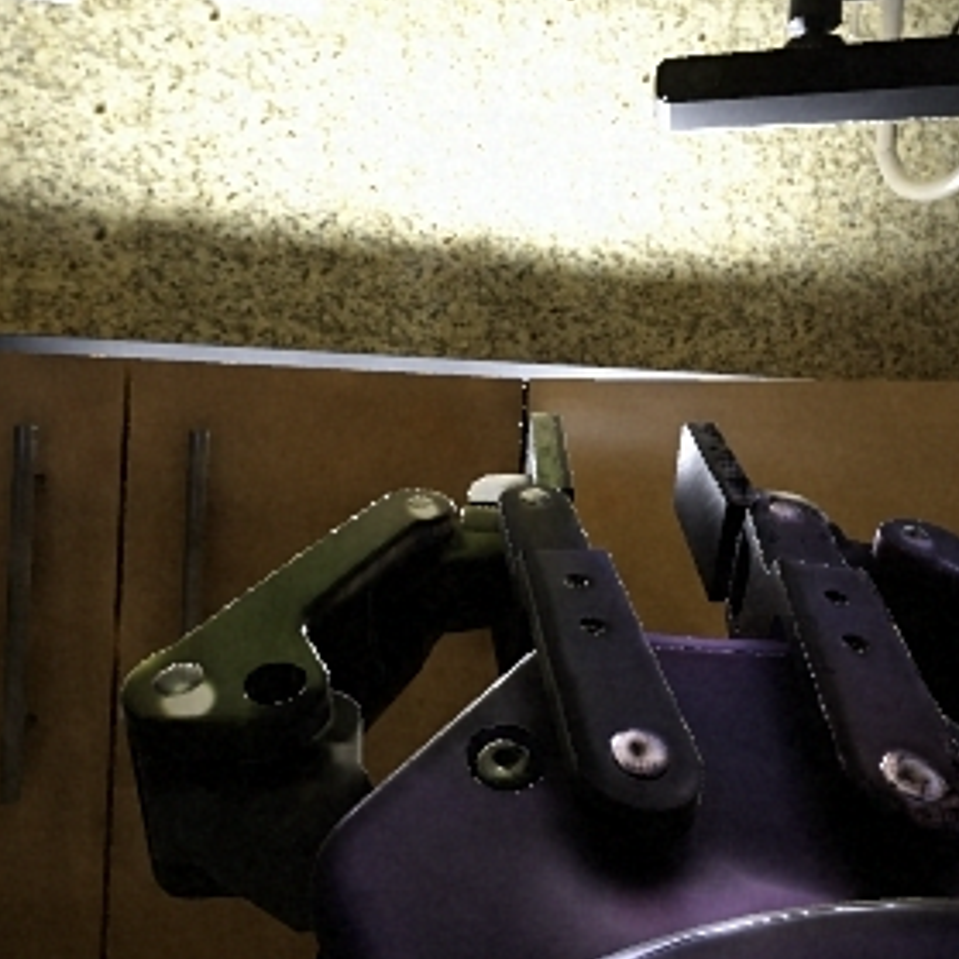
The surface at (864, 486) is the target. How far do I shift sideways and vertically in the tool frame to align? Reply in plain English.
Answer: To center the surface at (864, 486) on the tool axis, the gripper moves 99 mm to the right and 47 mm down.
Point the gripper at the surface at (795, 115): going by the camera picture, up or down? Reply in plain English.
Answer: To point straight at the surface at (795, 115), the robot's hand shifts in its camera picture up.
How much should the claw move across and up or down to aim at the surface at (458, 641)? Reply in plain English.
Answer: Relative to where the gripper currently aims, the surface at (458, 641) lies 55 mm to the left and 290 mm down.
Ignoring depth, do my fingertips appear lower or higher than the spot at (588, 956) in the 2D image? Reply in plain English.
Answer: The fingertips are higher in the 2D image.
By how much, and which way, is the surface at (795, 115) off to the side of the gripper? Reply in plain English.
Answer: Seen from the wrist camera, the surface at (795, 115) is offset from the fingertips by 140 mm to the right.
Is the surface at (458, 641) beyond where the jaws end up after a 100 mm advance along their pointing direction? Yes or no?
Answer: yes
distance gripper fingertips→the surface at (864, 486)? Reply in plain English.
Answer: The Euclidean distance from the gripper fingertips to the surface at (864, 486) is 135 mm.
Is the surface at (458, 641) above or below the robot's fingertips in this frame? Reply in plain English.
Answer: In the frame, the surface at (458, 641) is below the robot's fingertips.
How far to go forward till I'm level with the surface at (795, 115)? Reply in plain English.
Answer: Depth-wise, along the approach, the surface at (795, 115) lies in front of the fingers by 309 mm.
